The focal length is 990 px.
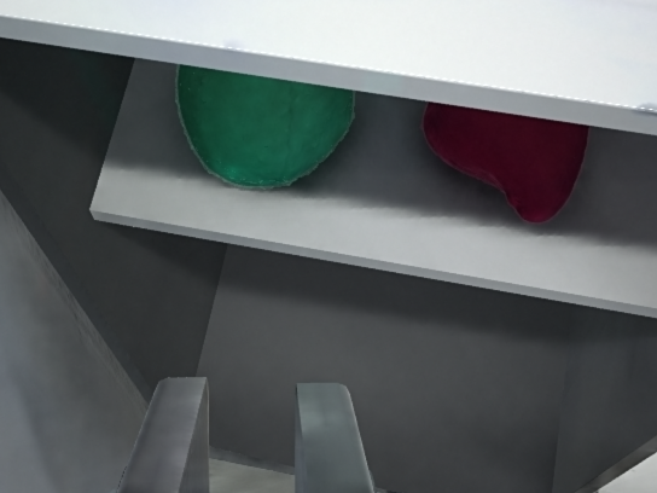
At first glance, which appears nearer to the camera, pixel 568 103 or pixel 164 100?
pixel 568 103

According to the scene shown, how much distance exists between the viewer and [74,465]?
28.5cm

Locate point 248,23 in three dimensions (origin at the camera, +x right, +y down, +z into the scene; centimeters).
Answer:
(-1.7, -4.7, 21.1)

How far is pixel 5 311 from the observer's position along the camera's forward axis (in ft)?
0.833

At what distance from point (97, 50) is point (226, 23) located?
30 mm

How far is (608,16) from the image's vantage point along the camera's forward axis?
21.1 cm

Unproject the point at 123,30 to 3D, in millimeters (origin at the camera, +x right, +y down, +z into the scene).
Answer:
(-43, -46, 210)

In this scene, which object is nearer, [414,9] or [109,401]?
[414,9]

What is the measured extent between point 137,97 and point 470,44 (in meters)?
0.215

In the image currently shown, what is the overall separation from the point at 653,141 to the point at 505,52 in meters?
0.199

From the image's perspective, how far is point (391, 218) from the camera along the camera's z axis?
1.229ft

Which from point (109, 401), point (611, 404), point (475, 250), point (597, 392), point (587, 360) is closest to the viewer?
point (475, 250)

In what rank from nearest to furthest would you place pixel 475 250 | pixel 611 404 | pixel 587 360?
pixel 475 250 → pixel 611 404 → pixel 587 360

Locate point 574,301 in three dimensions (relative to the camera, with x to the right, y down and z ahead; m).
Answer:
(0.090, 0.020, 0.369)

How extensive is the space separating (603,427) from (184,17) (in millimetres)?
383

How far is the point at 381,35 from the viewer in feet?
0.688

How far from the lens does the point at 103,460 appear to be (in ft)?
1.108

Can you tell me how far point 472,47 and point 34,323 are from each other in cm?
15.4

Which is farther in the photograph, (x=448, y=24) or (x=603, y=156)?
(x=603, y=156)

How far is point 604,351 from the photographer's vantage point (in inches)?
21.76

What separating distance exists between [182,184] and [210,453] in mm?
305

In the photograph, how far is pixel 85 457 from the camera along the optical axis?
306 mm

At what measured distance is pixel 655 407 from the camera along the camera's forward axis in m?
0.434
